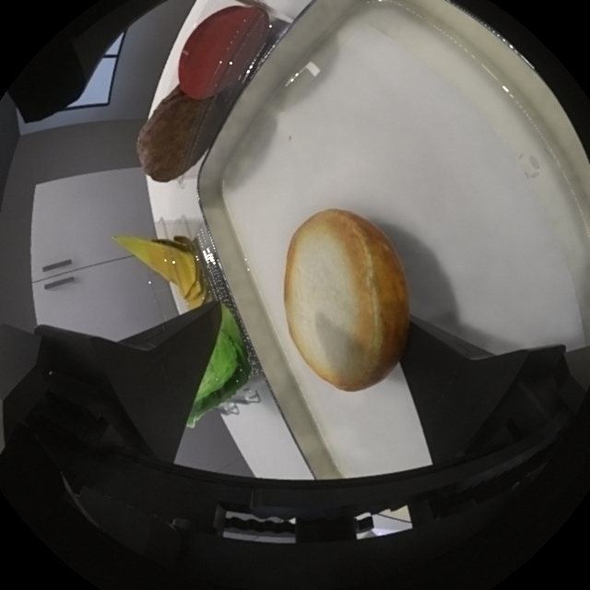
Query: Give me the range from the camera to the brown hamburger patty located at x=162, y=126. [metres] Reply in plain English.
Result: It's about 0.133 m away.
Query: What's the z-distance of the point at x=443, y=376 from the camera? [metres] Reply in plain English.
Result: About 0.070 m from the camera.
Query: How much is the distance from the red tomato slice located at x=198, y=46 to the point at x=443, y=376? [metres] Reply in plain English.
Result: They're about 0.207 m apart.
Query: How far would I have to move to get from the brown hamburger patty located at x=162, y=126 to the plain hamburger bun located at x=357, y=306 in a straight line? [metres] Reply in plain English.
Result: Looks like 0.184 m.
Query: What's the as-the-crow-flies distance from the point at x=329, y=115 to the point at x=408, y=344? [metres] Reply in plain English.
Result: They're about 0.140 m apart.
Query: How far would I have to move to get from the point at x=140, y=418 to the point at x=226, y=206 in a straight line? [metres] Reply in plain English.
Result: Somewhere around 0.224 m.
